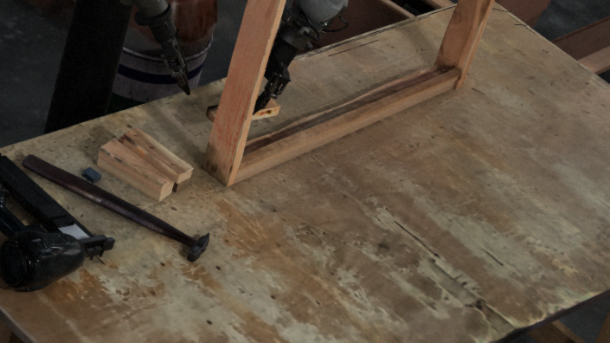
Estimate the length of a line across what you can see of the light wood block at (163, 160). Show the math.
Physical size: about 16.2 cm
Edge pixels: (126, 132), (187, 178)
Size in the image = sqrt((187 - 126)^2 + (178 - 132)^2) = 76 px
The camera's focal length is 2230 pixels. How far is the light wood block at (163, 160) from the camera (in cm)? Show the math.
Depth = focal length * physical size / size in the image = 2230 * 16.2 / 76 = 475.3 cm
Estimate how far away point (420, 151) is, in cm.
485.0
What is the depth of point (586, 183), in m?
4.89
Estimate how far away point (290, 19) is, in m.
4.55
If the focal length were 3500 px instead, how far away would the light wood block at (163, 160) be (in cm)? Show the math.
Depth = focal length * physical size / size in the image = 3500 * 16.2 / 76 = 746.1 cm
